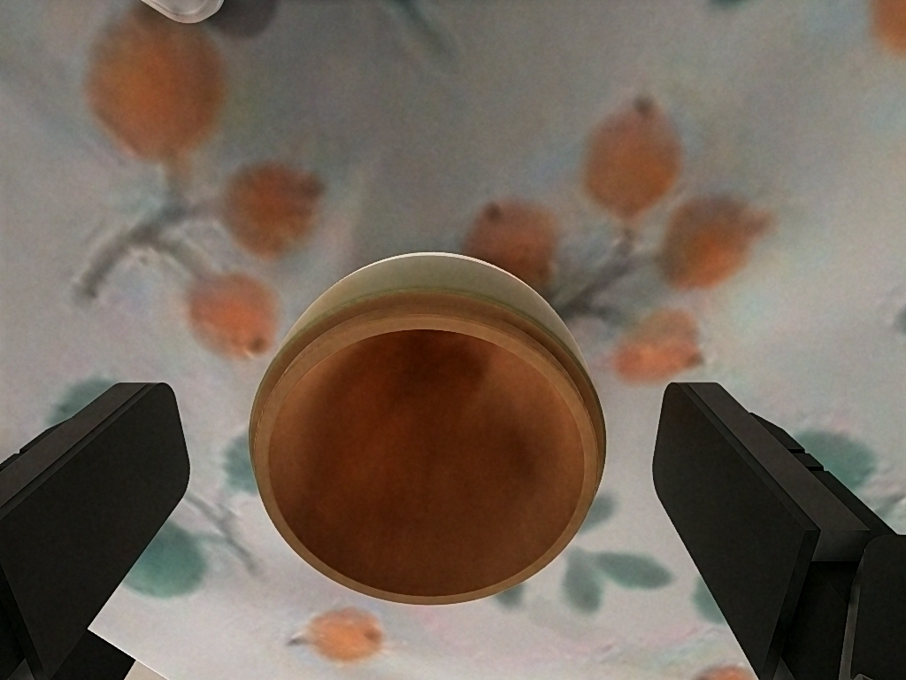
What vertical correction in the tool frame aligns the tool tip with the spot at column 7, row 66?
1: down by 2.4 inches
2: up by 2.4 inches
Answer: 2: up by 2.4 inches
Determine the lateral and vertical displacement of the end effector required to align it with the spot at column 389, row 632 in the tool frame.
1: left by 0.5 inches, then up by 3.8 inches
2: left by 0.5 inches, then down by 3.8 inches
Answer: 2: left by 0.5 inches, then down by 3.8 inches
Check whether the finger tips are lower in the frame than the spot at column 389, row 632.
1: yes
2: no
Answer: 2: no
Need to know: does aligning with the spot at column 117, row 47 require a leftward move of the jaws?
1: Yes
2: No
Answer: 1: Yes
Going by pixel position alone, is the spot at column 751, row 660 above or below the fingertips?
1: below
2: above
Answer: 1: below
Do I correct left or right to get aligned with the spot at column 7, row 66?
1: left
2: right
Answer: 1: left
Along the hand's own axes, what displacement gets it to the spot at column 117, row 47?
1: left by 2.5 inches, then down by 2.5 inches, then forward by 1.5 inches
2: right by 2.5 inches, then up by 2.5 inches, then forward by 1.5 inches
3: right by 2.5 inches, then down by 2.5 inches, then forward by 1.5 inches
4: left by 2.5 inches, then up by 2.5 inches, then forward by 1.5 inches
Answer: 4: left by 2.5 inches, then up by 2.5 inches, then forward by 1.5 inches
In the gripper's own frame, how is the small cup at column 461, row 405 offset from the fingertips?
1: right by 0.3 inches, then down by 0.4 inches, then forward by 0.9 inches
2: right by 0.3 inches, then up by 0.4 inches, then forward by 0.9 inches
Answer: 1: right by 0.3 inches, then down by 0.4 inches, then forward by 0.9 inches
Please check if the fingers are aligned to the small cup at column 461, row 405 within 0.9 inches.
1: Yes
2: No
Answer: 1: Yes
